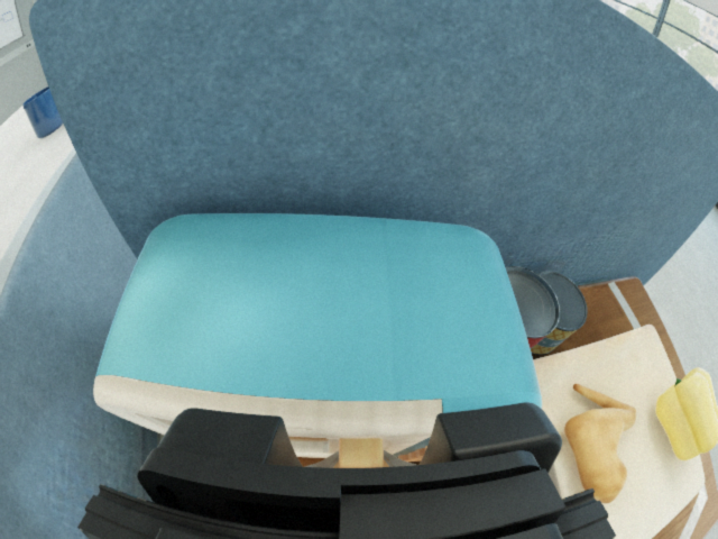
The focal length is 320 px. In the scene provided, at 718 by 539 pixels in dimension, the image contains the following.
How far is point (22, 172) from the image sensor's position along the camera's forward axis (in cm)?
34.3

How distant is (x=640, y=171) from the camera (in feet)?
0.63

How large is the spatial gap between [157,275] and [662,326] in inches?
21.37

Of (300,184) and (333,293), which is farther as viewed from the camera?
(300,184)

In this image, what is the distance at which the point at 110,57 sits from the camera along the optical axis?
0.299 ft

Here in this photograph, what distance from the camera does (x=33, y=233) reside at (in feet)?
0.52

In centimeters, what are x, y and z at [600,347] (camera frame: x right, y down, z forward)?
(16.5, 5.3, 17.3)

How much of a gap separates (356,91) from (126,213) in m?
0.15

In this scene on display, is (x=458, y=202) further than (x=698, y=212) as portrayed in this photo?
No

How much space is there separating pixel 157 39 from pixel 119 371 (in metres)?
0.14

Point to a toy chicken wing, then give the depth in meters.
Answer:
[596, 441], 0.118 meters

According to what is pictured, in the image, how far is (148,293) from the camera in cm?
12.2

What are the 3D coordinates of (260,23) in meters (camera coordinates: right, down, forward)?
(-0.040, -0.100, 0.100)

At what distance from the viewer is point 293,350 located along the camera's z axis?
114mm

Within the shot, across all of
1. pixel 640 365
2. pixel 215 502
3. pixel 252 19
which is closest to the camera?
pixel 215 502

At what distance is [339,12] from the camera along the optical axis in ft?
0.34

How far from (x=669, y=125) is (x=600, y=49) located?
0.12m

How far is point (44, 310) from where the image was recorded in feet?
0.51

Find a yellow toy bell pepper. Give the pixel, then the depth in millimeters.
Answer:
(693, 398), 108 millimeters
